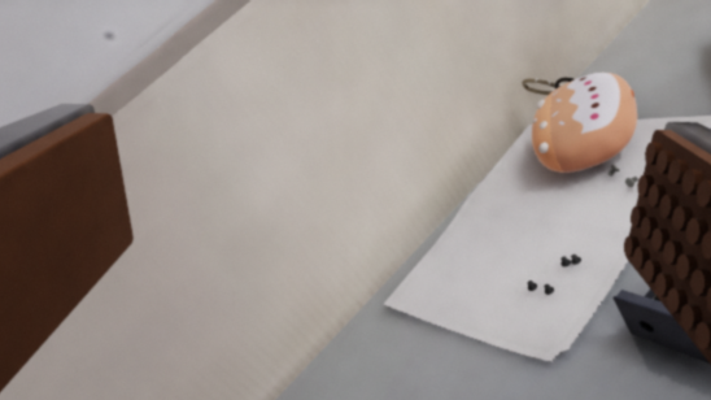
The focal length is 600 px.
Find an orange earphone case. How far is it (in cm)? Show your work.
Position in the image: (600, 133)
Edges: (532, 128), (636, 110)
Span in the image = √((636 - 532)² + (128 - 110)²) = 106 px
True span ≈ 5.9 cm
Depth = focal length × true span / span in the image = 600 × 5.9 / 106 = 33.4 cm
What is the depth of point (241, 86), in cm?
33.5
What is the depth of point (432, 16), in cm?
38.9
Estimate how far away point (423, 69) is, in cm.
39.5
